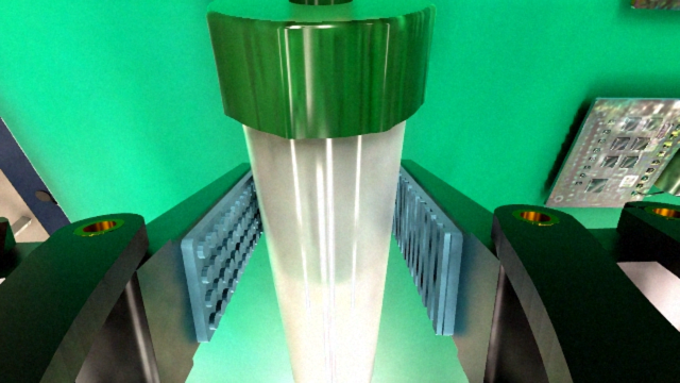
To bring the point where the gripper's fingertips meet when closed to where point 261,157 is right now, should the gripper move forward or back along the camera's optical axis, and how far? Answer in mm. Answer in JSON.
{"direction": "back", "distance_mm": 38}

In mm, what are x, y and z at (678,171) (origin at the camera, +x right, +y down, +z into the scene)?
(138, -8, 135)

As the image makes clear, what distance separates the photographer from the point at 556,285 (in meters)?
0.032

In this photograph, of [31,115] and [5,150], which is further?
[5,150]

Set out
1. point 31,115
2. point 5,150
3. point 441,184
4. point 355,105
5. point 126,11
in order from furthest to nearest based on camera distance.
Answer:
point 5,150
point 31,115
point 126,11
point 441,184
point 355,105

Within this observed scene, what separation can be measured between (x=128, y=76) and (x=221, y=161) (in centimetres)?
4.5

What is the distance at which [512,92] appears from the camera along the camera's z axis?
0.417 ft

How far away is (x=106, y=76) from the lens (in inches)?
4.72

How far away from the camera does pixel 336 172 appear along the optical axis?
0.076 meters

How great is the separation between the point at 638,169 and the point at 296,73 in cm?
15.7

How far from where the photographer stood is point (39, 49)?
0.114m

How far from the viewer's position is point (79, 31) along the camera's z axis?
0.111 m

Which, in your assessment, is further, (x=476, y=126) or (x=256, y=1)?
(x=476, y=126)

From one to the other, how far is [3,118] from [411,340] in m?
0.250

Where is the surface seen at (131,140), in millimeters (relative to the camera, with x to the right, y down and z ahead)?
(-86, -21, 136)

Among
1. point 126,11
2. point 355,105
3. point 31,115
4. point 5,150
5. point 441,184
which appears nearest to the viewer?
point 355,105

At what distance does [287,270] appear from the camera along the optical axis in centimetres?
10.3

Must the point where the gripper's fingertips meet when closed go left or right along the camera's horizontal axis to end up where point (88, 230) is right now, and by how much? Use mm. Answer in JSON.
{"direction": "left", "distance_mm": 32}

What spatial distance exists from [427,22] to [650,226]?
0.051m

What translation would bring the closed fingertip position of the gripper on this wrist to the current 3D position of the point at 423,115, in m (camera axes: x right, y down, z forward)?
(0.038, -0.031, 0.015)

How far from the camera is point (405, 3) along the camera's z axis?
69 millimetres

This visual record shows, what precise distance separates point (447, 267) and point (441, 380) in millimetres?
264

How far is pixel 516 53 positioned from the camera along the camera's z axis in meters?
0.119

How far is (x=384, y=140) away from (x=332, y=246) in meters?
0.033

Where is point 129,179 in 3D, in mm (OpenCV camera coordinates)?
(-94, -5, 147)

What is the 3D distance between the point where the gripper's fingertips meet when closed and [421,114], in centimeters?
5.1
